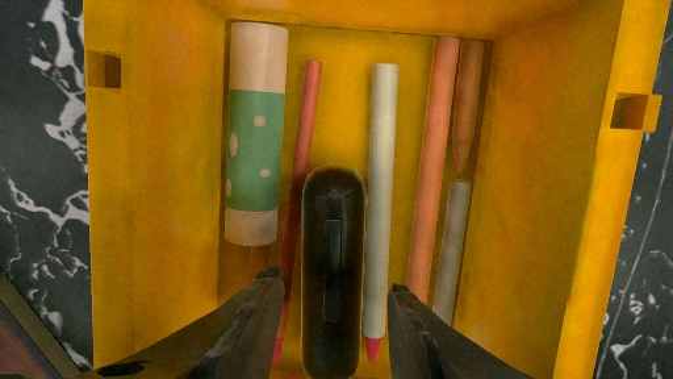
the short grey pen @ (454, 240) distance from the orange-brown pen @ (462, 145) - 4 centimetres
the light orange writing utensil @ (422, 241) distance from lens - 17 centimetres
camera-to-orange-brown pen @ (462, 145) distance - 16 centimetres
the spot at (263, 45) camera range - 15 centimetres
depth reading for the short grey pen @ (454, 240) - 17 centimetres
